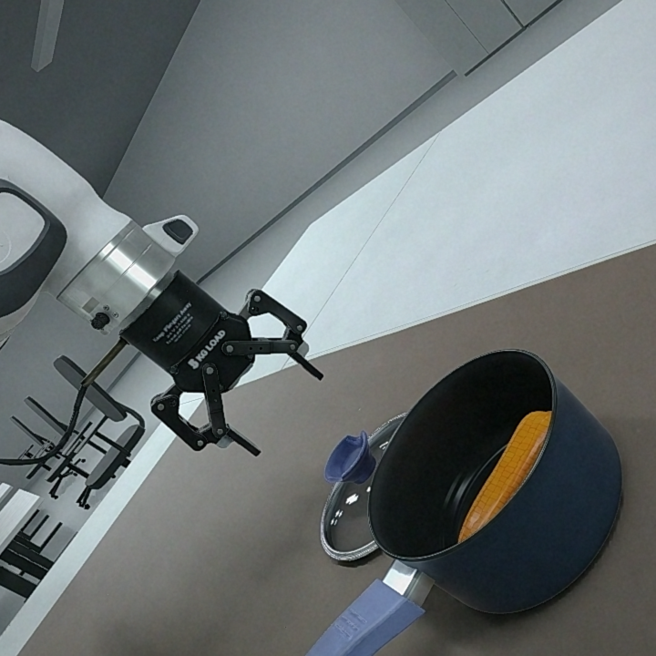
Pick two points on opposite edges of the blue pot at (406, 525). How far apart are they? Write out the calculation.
Real size ≈ 17.0 cm
Opposite edges: (369, 485), (587, 567)
Apparent size = √((587 − 369)² + (567 − 485)²) = 233 px
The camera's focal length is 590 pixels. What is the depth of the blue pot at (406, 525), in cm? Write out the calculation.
Depth = focal length × real size / apparent size = 590 × 17.0 / 233 = 43.0 cm
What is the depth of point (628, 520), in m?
0.37
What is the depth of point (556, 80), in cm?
112.3
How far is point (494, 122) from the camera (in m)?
1.25
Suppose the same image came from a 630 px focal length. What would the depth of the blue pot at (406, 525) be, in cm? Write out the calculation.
Depth = focal length × real size / apparent size = 630 × 17.0 / 233 = 46.0 cm
